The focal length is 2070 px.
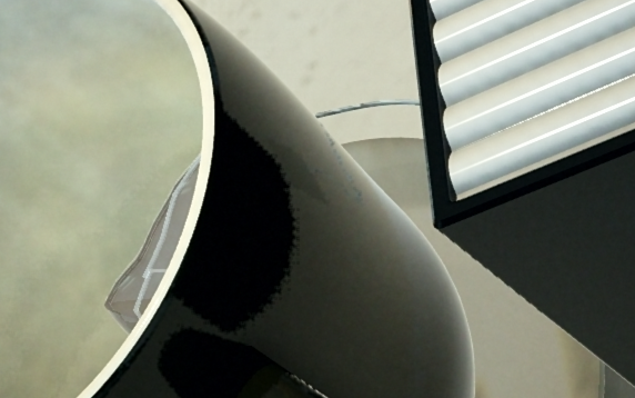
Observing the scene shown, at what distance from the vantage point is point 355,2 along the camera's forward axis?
16.91 inches

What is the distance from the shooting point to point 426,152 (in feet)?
0.620

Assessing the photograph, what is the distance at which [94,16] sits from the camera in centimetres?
33.6

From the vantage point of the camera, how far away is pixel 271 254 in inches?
11.53

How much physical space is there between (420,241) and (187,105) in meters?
0.047

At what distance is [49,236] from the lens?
370 millimetres

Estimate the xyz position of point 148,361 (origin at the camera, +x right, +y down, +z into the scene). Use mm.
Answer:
(-23, 22, 280)

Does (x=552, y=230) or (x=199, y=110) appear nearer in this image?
(x=552, y=230)

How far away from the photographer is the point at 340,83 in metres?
0.422

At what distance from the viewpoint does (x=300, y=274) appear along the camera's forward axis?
0.299 meters

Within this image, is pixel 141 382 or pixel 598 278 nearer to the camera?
pixel 598 278

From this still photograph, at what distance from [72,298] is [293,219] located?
0.293 feet

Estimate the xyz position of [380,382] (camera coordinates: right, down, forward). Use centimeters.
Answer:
(1.0, 2.8, 31.9)

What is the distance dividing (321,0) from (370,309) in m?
0.134

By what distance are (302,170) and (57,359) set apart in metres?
0.090

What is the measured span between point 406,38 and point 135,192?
0.074 meters

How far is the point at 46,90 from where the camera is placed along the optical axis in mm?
352

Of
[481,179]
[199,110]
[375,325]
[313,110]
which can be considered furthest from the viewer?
[313,110]

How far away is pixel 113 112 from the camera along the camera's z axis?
0.358 m

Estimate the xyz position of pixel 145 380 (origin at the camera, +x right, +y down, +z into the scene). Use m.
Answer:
(-0.023, 0.025, 0.282)

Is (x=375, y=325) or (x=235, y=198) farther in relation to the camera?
(x=375, y=325)

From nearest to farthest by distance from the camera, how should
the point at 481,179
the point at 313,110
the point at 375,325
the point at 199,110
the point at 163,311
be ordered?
1. the point at 481,179
2. the point at 163,311
3. the point at 375,325
4. the point at 199,110
5. the point at 313,110
